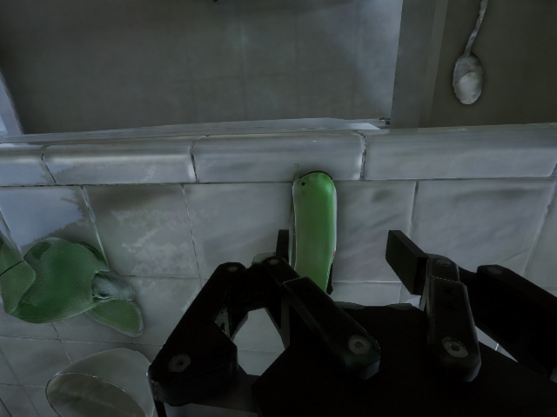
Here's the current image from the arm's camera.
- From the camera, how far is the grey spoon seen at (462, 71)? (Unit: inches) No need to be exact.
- 13 inches
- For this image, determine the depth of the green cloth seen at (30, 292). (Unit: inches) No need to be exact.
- 10 inches
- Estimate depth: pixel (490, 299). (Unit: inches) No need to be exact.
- 4 inches
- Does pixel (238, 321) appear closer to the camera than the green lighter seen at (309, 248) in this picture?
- Yes
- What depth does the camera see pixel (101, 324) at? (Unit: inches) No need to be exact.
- 13 inches
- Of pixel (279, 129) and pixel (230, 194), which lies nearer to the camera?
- Pixel (230, 194)
